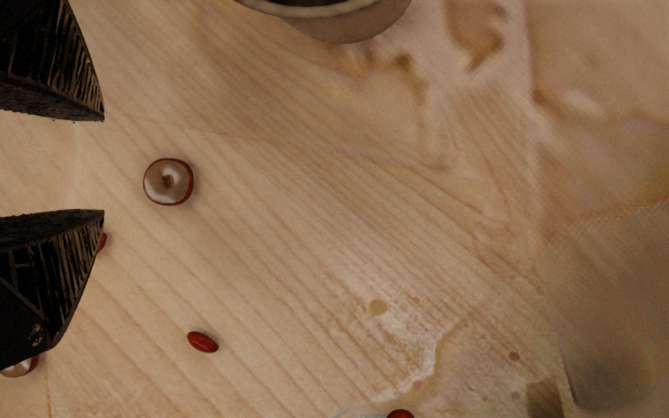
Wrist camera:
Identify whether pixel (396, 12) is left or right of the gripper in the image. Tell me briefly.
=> I'm going with right.
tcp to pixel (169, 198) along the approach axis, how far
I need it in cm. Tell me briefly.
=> 4.2 cm.
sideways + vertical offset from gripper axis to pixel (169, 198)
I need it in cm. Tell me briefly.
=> Approximately 0.9 cm to the right and 1.1 cm down.
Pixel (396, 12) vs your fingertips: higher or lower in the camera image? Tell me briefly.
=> Pixel (396, 12) is higher in the camera image.
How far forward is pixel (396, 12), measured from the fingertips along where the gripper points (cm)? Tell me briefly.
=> Still 2.4 cm.
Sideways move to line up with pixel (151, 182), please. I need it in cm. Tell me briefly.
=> 0.2 cm to the right to line up with pixel (151, 182).
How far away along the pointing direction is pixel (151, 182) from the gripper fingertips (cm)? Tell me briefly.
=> 4.2 cm along the approach axis.
